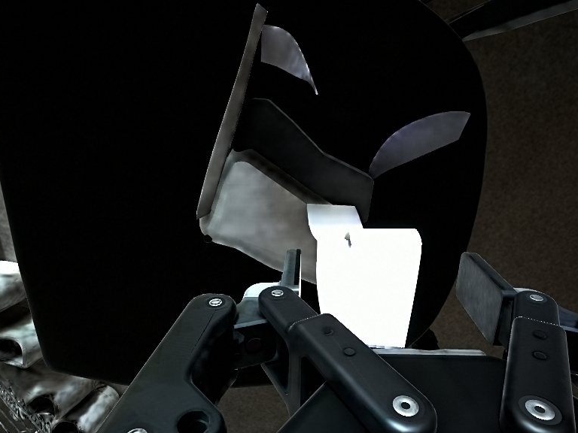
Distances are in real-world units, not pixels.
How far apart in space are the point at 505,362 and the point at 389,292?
83mm

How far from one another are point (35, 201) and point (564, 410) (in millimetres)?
422

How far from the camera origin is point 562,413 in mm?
67

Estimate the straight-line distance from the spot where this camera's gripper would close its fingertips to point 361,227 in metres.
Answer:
0.079

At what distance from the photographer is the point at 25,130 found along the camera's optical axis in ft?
1.138

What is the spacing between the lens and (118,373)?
0.442 meters

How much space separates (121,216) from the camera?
367 mm

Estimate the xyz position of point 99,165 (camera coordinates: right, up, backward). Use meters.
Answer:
(-0.170, 0.047, -0.351)

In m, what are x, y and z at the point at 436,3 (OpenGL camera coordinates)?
(0.282, 0.407, -0.695)

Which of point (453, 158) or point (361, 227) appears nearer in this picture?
point (361, 227)

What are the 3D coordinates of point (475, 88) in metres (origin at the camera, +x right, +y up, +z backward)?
(0.165, 0.113, -0.319)

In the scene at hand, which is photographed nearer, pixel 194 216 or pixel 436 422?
pixel 436 422

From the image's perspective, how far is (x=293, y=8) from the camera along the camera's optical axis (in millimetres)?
302

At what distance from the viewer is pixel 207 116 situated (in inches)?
13.06

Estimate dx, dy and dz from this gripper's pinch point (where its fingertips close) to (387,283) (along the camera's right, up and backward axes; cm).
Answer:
(0.7, -0.9, -0.6)

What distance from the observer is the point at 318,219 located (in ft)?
0.833

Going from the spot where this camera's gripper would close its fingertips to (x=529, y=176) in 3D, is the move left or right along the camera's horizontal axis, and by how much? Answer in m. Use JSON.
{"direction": "right", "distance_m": 0.495}

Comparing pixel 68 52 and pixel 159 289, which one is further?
pixel 159 289

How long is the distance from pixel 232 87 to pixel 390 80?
0.447 feet

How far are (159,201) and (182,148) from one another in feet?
0.187

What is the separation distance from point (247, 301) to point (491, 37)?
0.809 metres

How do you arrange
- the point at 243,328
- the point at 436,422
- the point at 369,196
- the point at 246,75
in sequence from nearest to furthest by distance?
the point at 436,422 < the point at 243,328 < the point at 246,75 < the point at 369,196

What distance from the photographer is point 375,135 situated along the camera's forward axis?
1.088ft

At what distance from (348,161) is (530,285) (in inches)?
31.62

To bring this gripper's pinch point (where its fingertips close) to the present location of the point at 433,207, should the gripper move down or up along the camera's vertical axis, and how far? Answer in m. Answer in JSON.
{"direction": "up", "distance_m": 0.032}

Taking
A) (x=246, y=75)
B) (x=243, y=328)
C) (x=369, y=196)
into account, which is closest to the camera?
(x=243, y=328)

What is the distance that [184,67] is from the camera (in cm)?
31.9
